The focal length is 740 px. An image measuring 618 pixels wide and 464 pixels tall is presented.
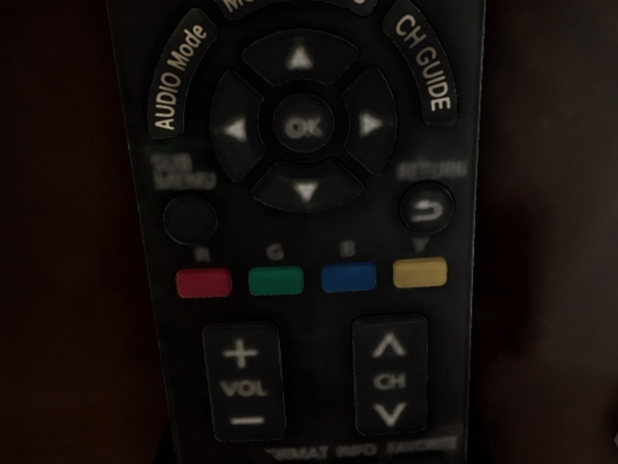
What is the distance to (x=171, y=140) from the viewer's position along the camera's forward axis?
0.337 feet

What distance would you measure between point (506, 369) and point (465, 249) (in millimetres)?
49

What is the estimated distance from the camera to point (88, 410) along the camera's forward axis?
6.09 inches

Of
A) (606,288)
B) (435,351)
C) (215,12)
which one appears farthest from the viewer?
(606,288)

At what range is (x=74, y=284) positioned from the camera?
14.3 centimetres

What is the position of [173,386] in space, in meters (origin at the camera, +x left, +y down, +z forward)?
(0.021, 0.025, 0.118)

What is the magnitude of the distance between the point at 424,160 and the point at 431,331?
28 mm

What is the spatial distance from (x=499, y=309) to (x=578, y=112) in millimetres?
40

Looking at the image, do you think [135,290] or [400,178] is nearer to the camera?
[400,178]

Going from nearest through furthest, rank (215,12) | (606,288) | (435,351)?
(215,12) → (435,351) → (606,288)

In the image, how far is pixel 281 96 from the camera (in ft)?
0.327

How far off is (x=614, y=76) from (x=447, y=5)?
45 millimetres

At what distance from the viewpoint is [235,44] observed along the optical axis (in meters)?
0.097

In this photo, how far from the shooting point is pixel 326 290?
0.110 m

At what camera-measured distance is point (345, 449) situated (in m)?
0.123

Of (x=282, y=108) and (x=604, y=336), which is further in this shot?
(x=604, y=336)

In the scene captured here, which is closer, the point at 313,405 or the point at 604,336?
the point at 313,405

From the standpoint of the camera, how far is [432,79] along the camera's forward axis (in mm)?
98

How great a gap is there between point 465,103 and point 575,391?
0.255 ft

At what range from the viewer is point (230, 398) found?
11.7 centimetres

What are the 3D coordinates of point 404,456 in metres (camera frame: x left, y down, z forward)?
(-0.016, 0.038, 0.124)

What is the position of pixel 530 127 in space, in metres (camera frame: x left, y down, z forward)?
(-0.039, -0.018, 0.129)

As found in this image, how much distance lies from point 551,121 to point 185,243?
2.63 inches
